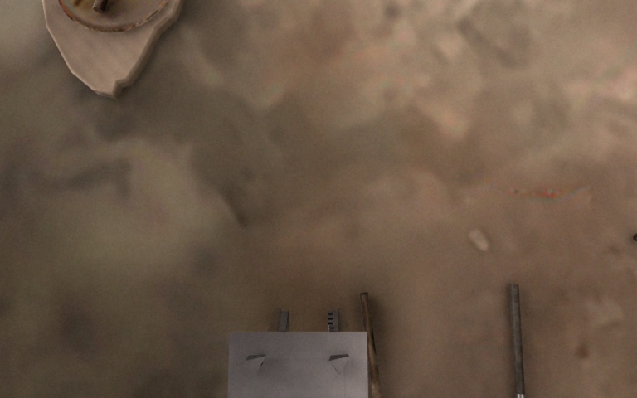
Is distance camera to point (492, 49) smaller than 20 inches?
Yes
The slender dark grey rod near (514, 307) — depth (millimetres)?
About 236 millimetres
